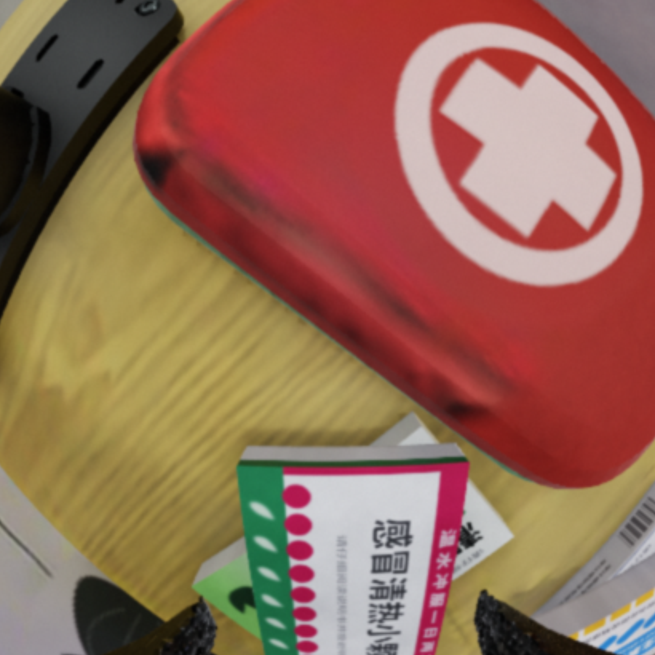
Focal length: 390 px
Ranking the point at column 146, row 69 and the point at column 523, row 256 by depth, the farther comes out as the point at column 146, row 69.
Seen from the camera, the point at column 74, row 147 lies at a depth of 12.5 cm.
As far as I can tell, the point at column 633, row 337 is 9.1 cm from the camera.
Depth comparison of the point at column 628, row 16 and the point at column 269, row 579: the farther is the point at column 269, row 579.
The camera is separated from the point at column 582, row 130 by 8.6 cm.
